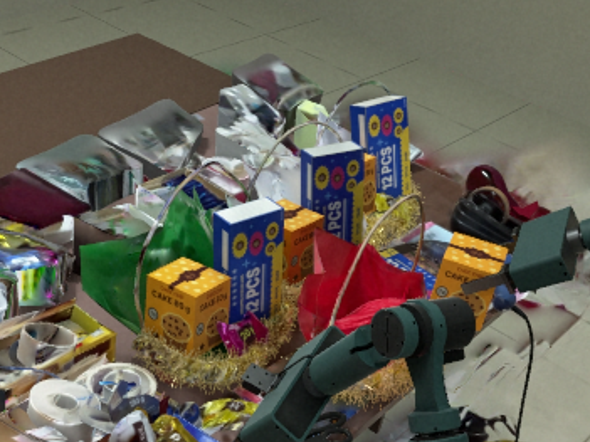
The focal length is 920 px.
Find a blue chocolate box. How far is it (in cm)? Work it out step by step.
Position in the image: (392, 148)
Endpoints: (378, 97), (383, 194)
Span in pixels = √((383 − 378)² + (194 − 97)²) = 97 px
Real span ≈ 17.6 cm
Distance from the camera = focal length × real span / span in pixels = 920 × 17.6 / 97 = 166.9 cm
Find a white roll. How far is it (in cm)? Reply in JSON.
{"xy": [54, 394], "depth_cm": 114.3}
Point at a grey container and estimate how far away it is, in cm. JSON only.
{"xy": [78, 168], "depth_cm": 168.3}
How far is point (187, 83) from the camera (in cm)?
217.9
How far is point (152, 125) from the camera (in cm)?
189.5
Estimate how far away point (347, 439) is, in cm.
128.5
